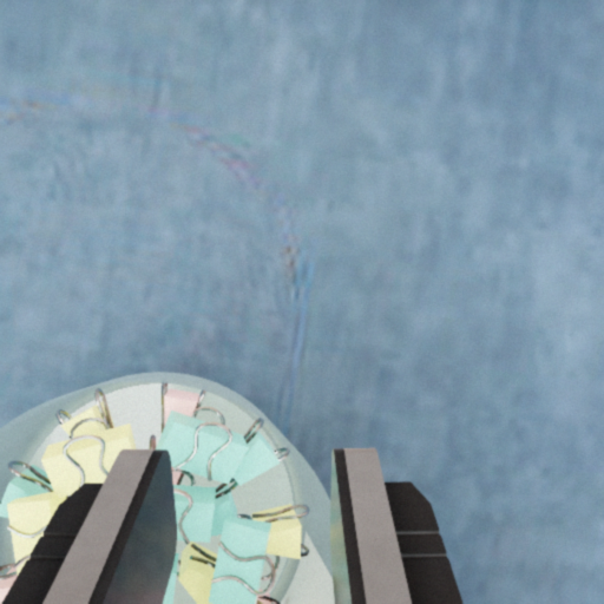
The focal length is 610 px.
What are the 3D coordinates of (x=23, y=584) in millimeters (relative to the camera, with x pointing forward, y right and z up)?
(74, -34, -34)

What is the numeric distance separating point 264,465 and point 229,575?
0.03 metres

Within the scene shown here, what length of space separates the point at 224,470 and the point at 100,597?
9.4 centimetres

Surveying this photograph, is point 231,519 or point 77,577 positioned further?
point 231,519

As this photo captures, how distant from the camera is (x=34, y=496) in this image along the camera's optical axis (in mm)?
155

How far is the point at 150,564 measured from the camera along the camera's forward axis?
0.09 m

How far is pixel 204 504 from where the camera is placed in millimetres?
154

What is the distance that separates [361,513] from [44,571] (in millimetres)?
41

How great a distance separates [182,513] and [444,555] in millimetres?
91

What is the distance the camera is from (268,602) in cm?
17.7

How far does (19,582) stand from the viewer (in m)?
0.07

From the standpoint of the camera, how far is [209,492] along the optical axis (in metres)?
0.16

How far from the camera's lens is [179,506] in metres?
0.15

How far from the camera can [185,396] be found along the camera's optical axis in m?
0.17

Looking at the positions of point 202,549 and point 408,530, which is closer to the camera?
point 408,530

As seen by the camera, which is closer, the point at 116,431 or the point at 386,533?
the point at 386,533

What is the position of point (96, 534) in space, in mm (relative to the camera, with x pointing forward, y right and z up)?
(76, -26, -29)
